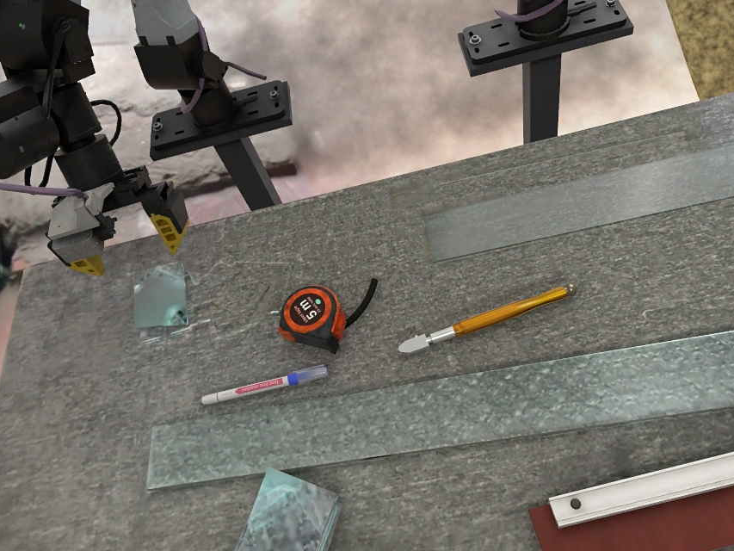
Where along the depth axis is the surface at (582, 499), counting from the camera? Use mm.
526
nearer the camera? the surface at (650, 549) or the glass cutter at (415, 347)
surface at (650, 549)
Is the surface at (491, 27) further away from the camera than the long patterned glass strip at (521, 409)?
Yep
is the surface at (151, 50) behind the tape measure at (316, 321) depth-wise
Yep
